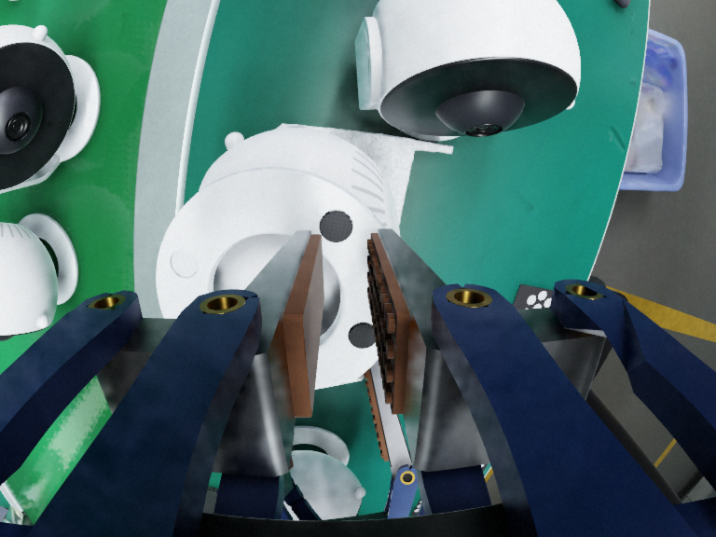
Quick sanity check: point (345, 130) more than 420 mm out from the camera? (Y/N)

N.

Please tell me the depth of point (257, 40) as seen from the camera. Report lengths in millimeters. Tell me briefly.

From where the picture was taken, point (257, 40) is about 207 mm away.

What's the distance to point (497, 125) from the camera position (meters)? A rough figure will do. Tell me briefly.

Measured from the camera, point (497, 125) is 0.15 m away.

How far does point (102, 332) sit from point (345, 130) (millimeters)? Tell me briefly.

In the real scene, point (345, 130) and point (102, 332) are separated by 188 mm, point to point.

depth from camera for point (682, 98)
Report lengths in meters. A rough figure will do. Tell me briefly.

In camera coordinates, point (682, 98) has a depth of 0.70 m.

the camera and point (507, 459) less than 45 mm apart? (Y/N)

Y.

